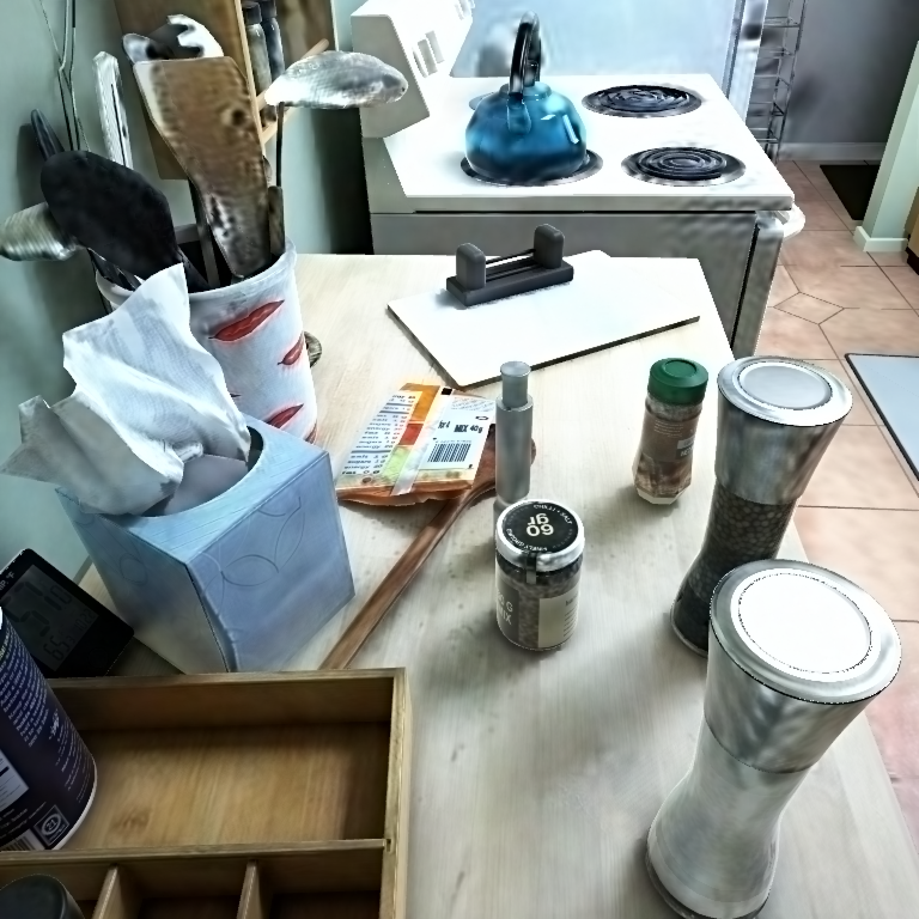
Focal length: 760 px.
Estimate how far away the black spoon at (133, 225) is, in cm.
48.6
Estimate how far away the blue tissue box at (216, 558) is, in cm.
48.9
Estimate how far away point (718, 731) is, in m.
0.296
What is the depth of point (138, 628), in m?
0.495
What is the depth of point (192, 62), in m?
0.534
